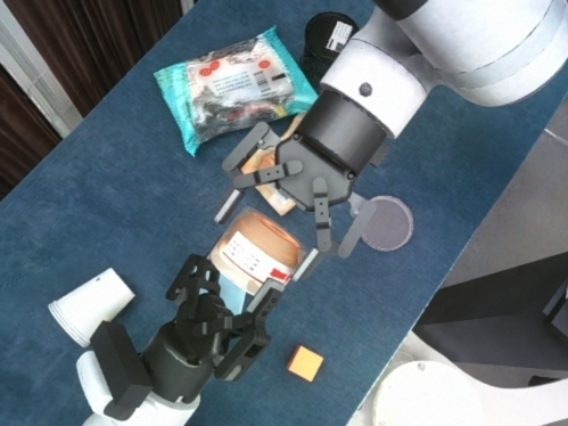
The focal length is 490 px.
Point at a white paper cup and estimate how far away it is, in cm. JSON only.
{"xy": [82, 313], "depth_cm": 62.6}
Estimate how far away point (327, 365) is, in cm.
69.3
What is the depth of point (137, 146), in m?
0.748
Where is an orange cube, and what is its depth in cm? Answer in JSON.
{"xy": [297, 365], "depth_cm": 65.6}
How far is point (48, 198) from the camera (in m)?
0.718
